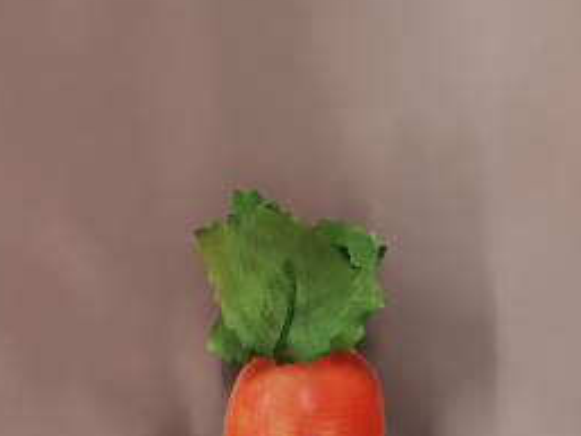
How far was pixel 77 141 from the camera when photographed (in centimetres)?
16.0

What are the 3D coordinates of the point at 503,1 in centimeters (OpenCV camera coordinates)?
(6.0, -6.0, 14.3)

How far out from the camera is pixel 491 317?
0.148 metres

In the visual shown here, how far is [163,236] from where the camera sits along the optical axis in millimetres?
158

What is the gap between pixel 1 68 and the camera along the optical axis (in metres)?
0.161

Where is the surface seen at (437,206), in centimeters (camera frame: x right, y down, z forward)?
(4.2, -0.3, 14.8)

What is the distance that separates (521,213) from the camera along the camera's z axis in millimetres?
146

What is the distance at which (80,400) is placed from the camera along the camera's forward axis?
163 millimetres

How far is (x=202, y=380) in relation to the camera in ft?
0.521

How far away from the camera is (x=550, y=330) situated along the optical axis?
0.146 m

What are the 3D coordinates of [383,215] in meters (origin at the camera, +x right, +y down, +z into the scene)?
(0.027, -0.001, 0.150)

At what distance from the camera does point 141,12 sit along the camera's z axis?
156 mm
